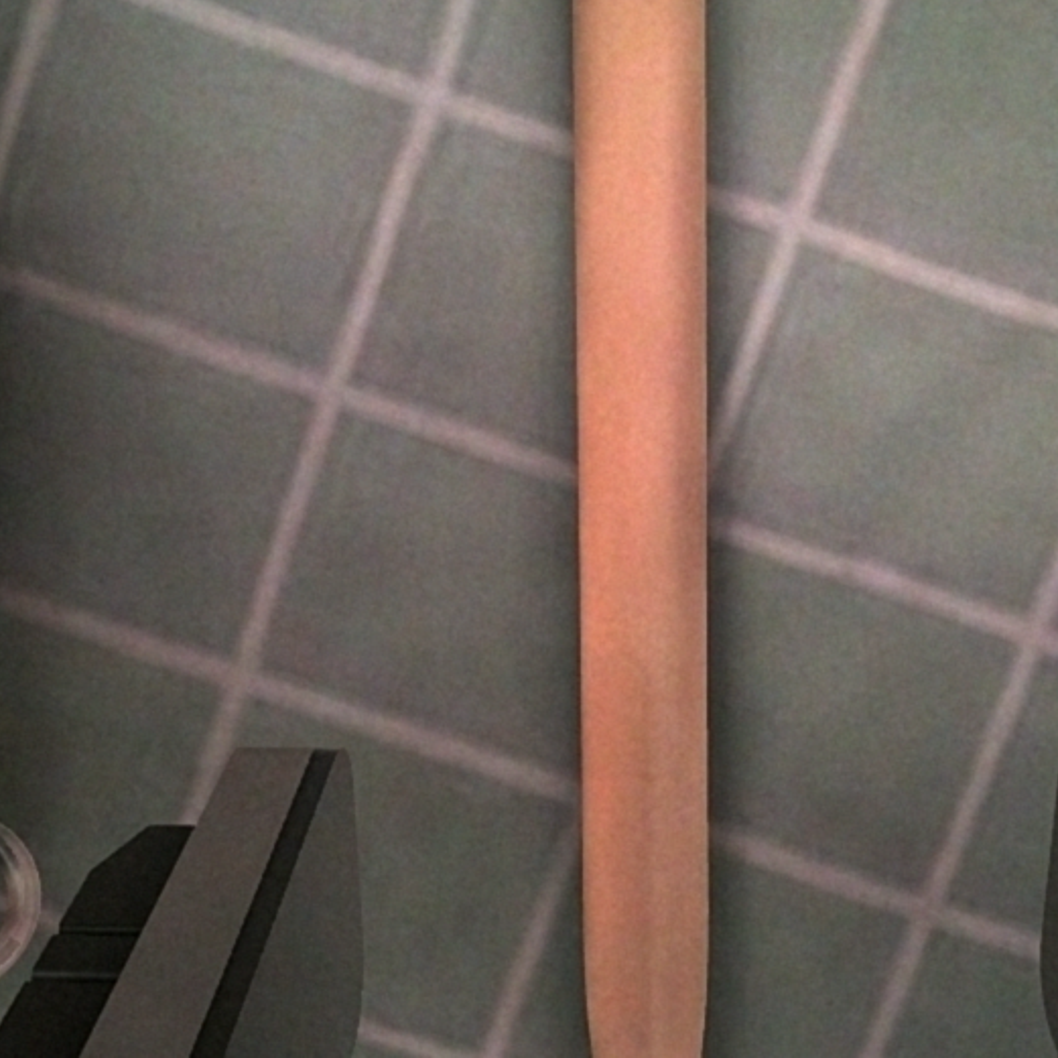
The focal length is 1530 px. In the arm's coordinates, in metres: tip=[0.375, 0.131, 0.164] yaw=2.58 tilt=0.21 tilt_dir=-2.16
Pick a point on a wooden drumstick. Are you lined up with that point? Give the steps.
Wooden drumstick: pixel (620, 256)
Spot straight below the gripper: (662, 636)
Gap right in the picture ≈ -0.005 m
Gap up in the picture ≈ 0.043 m
Picture right, in the arm's axes = (cos(yaw), sin(yaw)) = (cos(2.58), sin(2.58)) = (-0.846, 0.533)
Picture up, in the arm's axes = (-sin(yaw), cos(yaw)) = (-0.533, -0.846)
Move = gap right * picture right + gap up * picture up = -0.005 * (-0.846, 0.533) + 0.043 * (-0.533, -0.846) = (-0.019, -0.039) m
Goal = tip + move = (0.375, 0.131) + (-0.019, -0.039) = (0.356, 0.092) m
Length of the move = sqrt((-0.019)^2 + (-0.039)^2) = 0.043 m
Lined up (within 0.02 m)? 0.043 >= 0.02, so no
